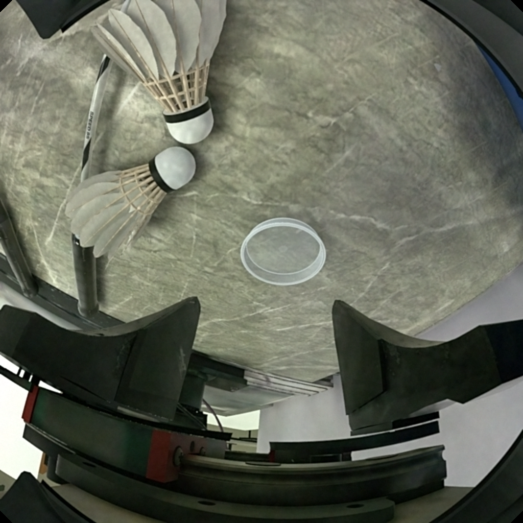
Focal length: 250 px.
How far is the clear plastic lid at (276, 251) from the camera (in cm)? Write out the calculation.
Physical size ~ 6.6 cm
Endpoints: (240, 251), (325, 251)
Size in the image = 325 - 240 = 85 px
Depth = focal length * physical size / size in the image = 250 * 6.6 / 85 = 19.4 cm
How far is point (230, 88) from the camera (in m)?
0.12
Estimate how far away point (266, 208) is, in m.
0.18
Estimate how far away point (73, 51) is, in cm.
8.9
